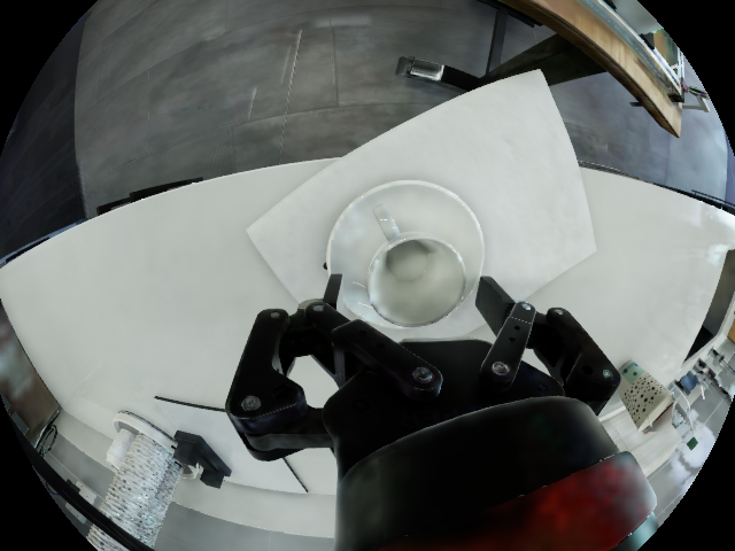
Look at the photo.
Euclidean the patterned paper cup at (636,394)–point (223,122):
1.467 m
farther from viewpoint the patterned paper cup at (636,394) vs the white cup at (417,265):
The patterned paper cup
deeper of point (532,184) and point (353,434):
Point (532,184)
